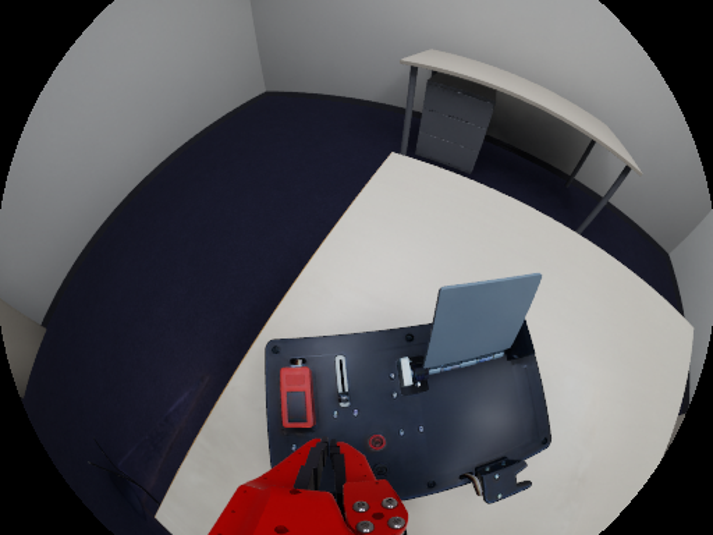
[request] What is the distance between the camera and the black task board box @ (424, 415)?
1: 9.7 centimeters
2: 17.2 centimeters
[reply] 2
[request] Give me the depth of the surface at (165, 390).
1: 41.6 centimeters
2: 83.9 centimeters
[reply] 2
[request] which is deeper the surface at (301, 296) or the surface at (398, 389)
1: the surface at (301, 296)
2: the surface at (398, 389)
[reply] 1
[request] For the log: distance between the surface at (301, 296) and the black task board box @ (424, 415)?
1: 41.6 centimeters
2: 10.5 centimeters
3: 20.9 centimeters
[reply] 3
[request] What's the depth to the surface at (532, 466)?
1: 8.7 centimeters
2: 39.8 centimeters
3: 18.6 centimeters
[reply] 3
[request] Of the two, the surface at (497, 247) and the surface at (127, 321), which is closest to the camera?
1: the surface at (127, 321)
2: the surface at (497, 247)
[reply] 2
[request] Estimate how far from the lens the surface at (386, 208) is.
1: 39.7 centimeters
2: 80.2 centimeters
3: 162.2 centimeters
[reply] 1
[request] How far would I have to move to get from the surface at (497, 247) to the surface at (386, 208) in a straight line?
1: 2.0 centimeters
2: 19.5 centimeters
3: 9.1 centimeters
4: 4.2 centimeters
[reply] 2
